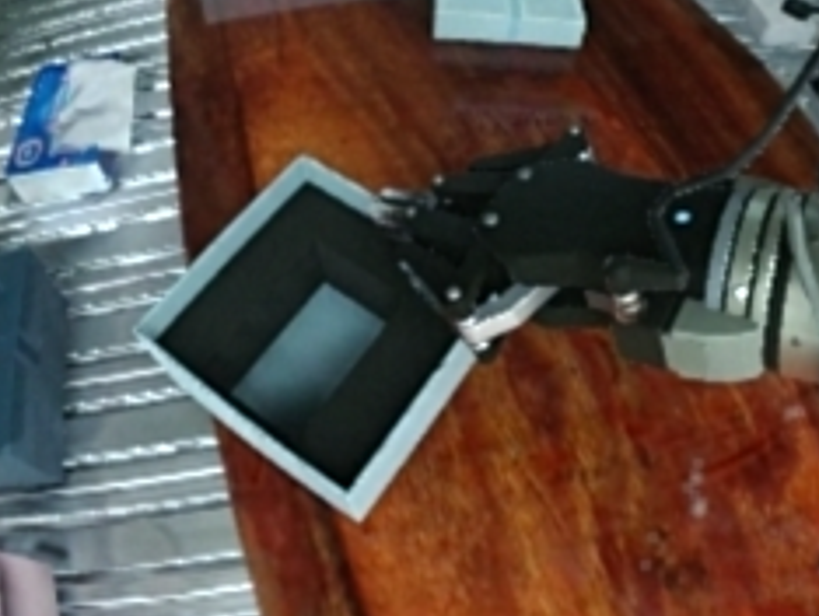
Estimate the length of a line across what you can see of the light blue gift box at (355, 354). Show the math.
Physical size ≈ 15.6 cm
Edges: (217, 241), (433, 418)
Size in pixels = √((433 - 217)² + (418 - 241)²) = 279 px
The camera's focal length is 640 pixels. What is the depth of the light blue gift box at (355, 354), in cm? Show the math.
Distance from the camera = focal length · physical size / size in pixels = 640 · 15.6 / 279 = 35.8 cm
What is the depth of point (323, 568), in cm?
35.5
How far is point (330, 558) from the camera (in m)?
0.36
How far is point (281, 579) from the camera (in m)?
0.35
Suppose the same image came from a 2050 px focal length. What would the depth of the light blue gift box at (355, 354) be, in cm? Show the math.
Distance from the camera = focal length · physical size / size in pixels = 2050 · 15.6 / 279 = 114.6 cm
